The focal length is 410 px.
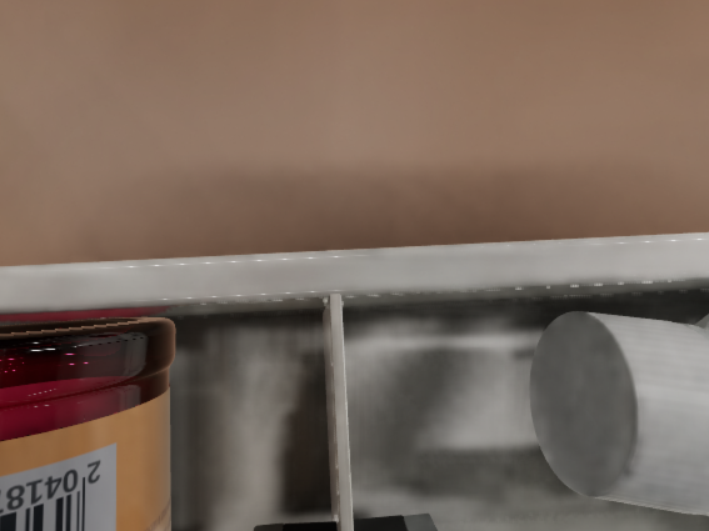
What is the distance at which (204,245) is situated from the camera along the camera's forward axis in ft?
0.38

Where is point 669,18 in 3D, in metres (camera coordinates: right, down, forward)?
(0.099, -0.079, 0.131)

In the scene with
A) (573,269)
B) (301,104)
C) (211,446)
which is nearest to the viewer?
(573,269)

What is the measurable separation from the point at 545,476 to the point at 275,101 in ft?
0.38

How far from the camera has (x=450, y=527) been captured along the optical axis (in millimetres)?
89

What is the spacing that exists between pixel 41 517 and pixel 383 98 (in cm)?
11.9

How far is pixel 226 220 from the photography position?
117 millimetres

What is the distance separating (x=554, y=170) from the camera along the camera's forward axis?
12.5 centimetres

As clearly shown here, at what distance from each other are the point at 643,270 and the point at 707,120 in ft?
0.35

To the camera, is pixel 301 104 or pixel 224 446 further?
pixel 301 104

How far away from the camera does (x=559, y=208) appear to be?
0.12 metres

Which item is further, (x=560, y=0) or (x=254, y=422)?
(x=560, y=0)

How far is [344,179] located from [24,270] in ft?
0.27

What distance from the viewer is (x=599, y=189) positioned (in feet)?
0.41

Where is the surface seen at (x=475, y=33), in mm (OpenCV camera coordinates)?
(38, -73, 126)

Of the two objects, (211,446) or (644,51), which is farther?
(644,51)

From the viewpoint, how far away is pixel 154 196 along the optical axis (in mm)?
116

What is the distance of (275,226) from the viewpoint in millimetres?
118

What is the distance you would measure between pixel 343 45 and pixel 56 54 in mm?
87

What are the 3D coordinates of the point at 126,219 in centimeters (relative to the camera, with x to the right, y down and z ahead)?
(-6.6, -1.4, 11.5)

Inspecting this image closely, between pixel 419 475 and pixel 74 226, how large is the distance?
111mm

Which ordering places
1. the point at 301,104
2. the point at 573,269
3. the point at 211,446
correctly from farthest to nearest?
the point at 301,104, the point at 211,446, the point at 573,269

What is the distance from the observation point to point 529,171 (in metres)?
0.12
